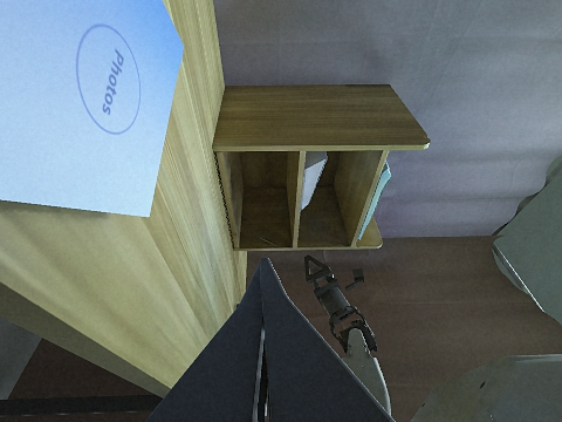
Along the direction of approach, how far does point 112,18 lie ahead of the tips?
55 mm

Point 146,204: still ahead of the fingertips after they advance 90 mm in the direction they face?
no

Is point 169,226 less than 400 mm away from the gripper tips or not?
yes

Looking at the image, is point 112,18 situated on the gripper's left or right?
left

